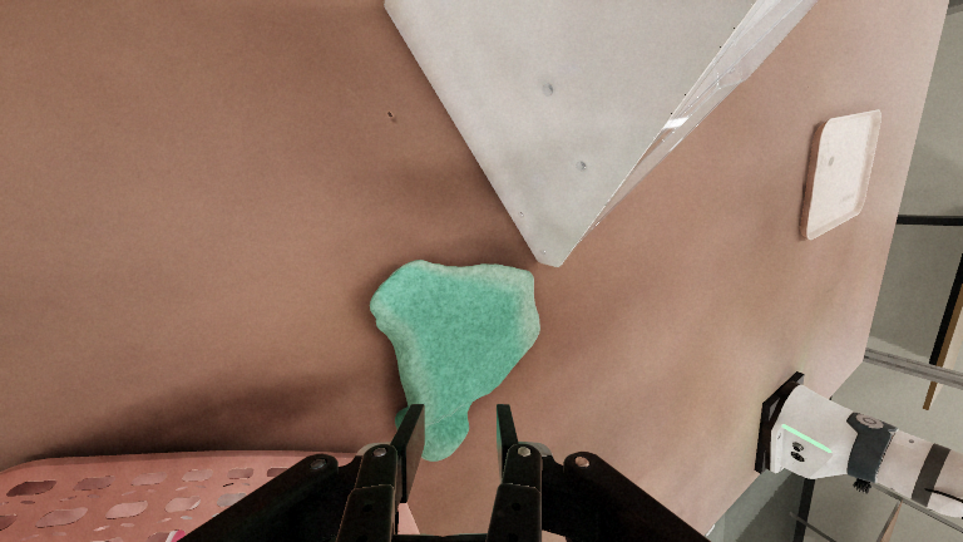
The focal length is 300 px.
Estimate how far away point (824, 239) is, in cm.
66.0
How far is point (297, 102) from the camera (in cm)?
19.3
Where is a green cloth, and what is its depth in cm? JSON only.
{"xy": [440, 348], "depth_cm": 24.2}
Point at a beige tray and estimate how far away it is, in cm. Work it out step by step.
Position in the image: (844, 139)
Edge pixels: (826, 231), (850, 114)
Span in pixels = √((850 - 826)² + (231 - 114)²) = 119 px
Real span ≈ 22.5 cm
Distance from the camera = focal length · real span / span in pixels = 300 · 22.5 / 119 = 56.7 cm
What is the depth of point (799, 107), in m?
0.496
